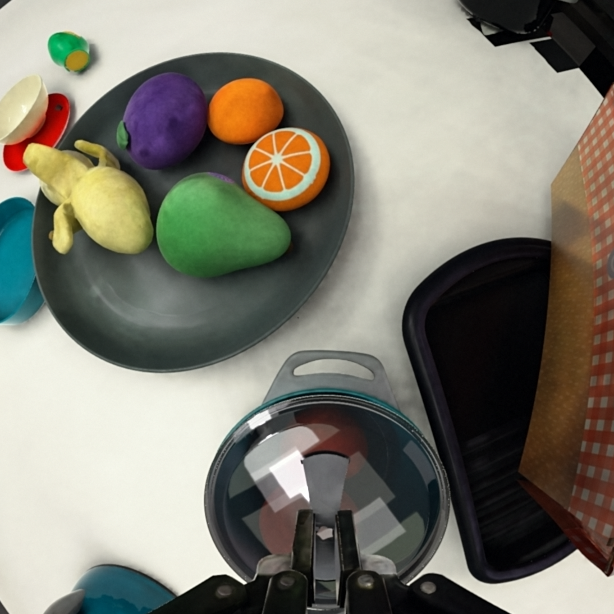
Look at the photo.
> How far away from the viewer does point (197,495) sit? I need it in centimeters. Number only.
23.3
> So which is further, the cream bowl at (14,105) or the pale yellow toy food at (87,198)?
cream bowl
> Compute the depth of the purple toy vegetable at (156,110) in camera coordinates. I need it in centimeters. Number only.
20.0
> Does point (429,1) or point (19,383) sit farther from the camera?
point (429,1)
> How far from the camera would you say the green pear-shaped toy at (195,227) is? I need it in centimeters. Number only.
18.9
